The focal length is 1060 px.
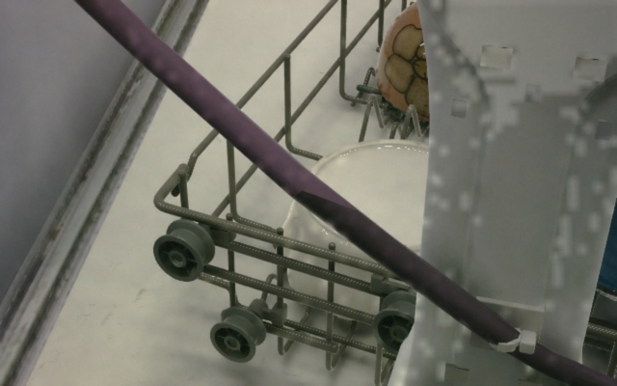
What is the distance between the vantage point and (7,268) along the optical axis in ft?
2.33

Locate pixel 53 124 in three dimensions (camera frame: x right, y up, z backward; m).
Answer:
(-0.185, 0.050, -0.769)

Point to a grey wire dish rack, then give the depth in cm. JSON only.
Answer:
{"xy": [179, 243], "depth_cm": 54.8}

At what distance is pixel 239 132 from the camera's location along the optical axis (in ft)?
0.76

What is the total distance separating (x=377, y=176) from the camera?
65.2 cm

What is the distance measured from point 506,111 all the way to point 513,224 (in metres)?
0.03

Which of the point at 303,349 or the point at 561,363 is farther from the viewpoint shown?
the point at 303,349

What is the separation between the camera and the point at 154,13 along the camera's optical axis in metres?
1.01

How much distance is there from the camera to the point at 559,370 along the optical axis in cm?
28.0

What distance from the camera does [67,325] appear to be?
2.058ft

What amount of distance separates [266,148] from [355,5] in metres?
0.73

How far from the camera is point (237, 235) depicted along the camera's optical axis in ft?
2.27

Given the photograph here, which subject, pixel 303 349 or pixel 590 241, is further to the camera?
pixel 303 349

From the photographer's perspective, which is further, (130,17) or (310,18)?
(310,18)

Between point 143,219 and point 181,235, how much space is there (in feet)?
0.55

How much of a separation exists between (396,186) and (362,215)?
1.317 ft

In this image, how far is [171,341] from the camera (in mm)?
618

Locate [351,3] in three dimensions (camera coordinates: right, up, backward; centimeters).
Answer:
(3.8, 17.0, -94.8)
